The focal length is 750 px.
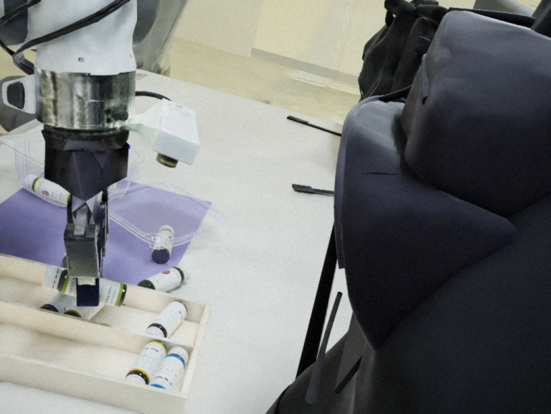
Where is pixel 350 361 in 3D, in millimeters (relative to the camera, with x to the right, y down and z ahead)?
(40, 82, 394)

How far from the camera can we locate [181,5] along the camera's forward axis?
2.24 m

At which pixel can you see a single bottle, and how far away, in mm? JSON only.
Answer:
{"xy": [176, 311], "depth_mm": 825}

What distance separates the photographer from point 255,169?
1403 millimetres

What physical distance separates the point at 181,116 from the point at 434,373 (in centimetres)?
46.1

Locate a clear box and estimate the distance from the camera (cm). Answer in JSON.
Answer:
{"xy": [139, 207], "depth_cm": 103.3}

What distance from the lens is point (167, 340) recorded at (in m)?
0.77

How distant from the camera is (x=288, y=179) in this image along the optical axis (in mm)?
1394

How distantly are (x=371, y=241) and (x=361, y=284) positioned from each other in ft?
0.07

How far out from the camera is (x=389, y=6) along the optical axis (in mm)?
1409

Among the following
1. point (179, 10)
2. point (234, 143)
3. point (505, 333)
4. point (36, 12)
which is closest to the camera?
point (505, 333)

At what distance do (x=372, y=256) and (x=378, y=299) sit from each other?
0.77 inches

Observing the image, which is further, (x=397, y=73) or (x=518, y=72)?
(x=397, y=73)

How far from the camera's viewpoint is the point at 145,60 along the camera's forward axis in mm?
2574

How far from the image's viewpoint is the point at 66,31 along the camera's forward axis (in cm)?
60.4

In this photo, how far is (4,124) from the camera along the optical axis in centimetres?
224.9

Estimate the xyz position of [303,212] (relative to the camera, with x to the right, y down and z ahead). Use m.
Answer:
(0.048, 0.009, 1.258)

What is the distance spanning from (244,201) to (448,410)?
95.5cm

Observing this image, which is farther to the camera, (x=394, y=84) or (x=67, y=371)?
(x=394, y=84)
